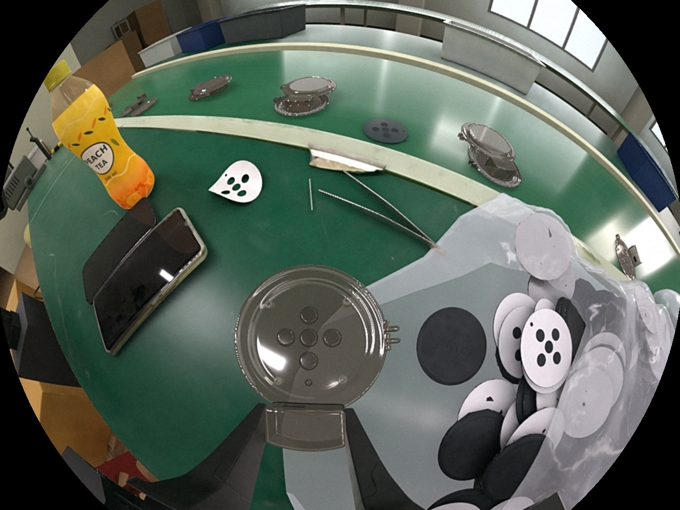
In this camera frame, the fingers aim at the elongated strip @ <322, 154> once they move up.
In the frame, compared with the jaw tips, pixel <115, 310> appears higher.
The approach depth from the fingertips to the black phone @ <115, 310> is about 6 centimetres.
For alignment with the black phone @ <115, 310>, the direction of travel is left.
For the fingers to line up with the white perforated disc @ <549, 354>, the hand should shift 18 centimetres right.
